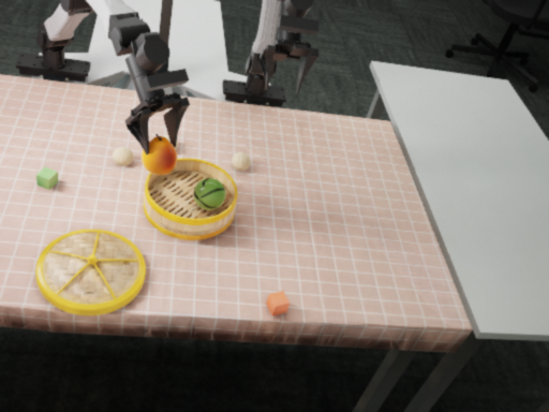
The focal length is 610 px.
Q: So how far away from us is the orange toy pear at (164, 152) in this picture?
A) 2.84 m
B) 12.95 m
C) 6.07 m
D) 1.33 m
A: D
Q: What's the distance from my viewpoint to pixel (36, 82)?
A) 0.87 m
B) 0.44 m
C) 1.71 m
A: C
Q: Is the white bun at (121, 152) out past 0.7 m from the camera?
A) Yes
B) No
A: A
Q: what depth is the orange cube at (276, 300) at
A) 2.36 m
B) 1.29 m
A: B
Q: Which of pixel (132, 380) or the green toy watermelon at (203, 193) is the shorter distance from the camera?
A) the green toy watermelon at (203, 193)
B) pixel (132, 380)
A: A
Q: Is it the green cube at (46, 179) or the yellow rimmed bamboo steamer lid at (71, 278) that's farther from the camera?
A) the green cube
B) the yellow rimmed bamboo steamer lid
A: A
